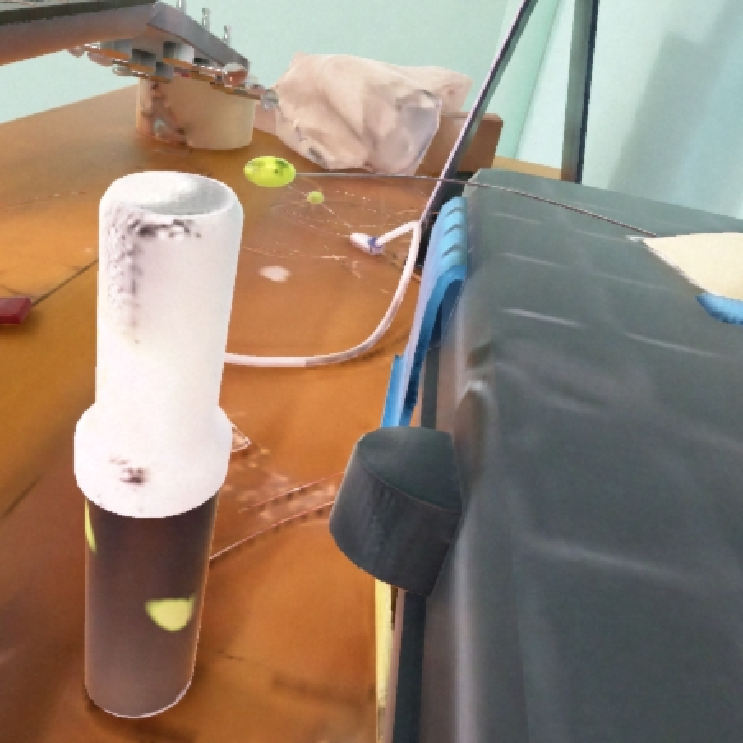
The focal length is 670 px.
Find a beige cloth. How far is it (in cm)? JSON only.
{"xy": [323, 119], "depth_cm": 53.1}
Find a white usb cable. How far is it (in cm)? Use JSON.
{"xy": [372, 242], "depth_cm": 38.4}
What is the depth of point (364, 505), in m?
0.074
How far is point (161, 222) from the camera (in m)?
0.084
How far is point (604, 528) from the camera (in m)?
0.059
